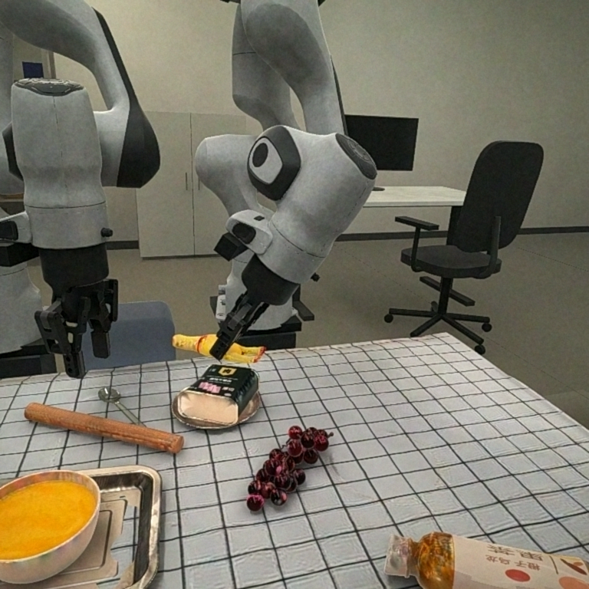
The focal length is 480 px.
**Question:** How far from the camera would you say the yellow rubber chicken at <196, 342> is? In cm, please. Roughly is fine. Return JSON.
**Answer:** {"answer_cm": 72}

**Question:** Looking at this photo, what's the depth of the dark red grapes at <268, 482>? In cm, please. Roughly is fine. Return JSON.
**Answer:** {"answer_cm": 57}

**Question:** Which is nearer to us in this shot, pixel <34, 180> or pixel <333, 83>? Return JSON.
**Answer:** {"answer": "pixel <34, 180>"}

**Question:** So how far away from us is the brown rolling pin at <116, 432> in this picture? In cm, please. Roughly is fine. Return JSON.
**Answer:** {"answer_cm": 66}

